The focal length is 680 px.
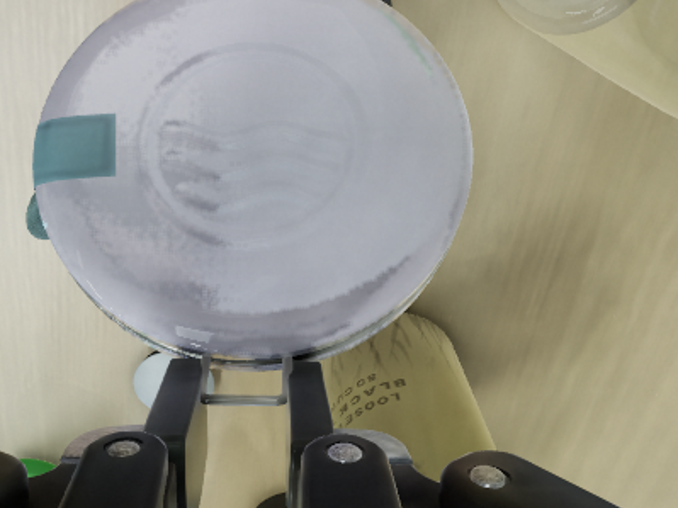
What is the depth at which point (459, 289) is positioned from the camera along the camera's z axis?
411mm

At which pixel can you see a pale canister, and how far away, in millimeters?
(291,226), 134 millimeters

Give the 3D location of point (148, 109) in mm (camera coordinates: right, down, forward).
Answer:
(-41, -31, 142)

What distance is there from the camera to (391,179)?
139 mm

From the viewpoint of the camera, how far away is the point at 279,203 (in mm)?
136

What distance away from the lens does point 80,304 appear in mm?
389

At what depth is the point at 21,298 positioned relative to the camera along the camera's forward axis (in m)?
0.382

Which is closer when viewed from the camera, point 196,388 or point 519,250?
point 196,388

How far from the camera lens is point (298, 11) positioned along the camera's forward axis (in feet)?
0.503

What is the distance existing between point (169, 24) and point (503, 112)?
246mm

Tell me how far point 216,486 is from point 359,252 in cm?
38.7

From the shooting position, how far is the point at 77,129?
139mm

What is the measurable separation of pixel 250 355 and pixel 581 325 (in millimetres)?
349

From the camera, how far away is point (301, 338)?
5.00 inches

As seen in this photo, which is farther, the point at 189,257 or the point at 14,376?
the point at 14,376

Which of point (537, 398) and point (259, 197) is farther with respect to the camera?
point (537, 398)

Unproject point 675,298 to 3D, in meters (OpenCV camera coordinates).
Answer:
(0.202, 0.028, 0.430)
